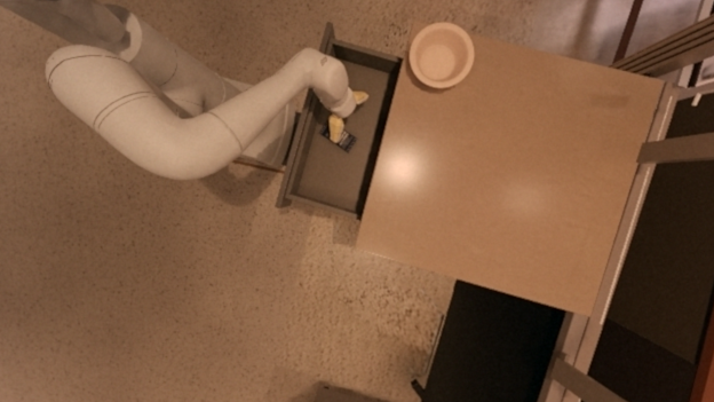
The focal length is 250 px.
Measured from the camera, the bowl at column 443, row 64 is 0.67 m away.
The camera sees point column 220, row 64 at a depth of 1.56 m.
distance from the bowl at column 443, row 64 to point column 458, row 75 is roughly 0.06 m
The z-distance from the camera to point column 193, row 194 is 1.61 m.
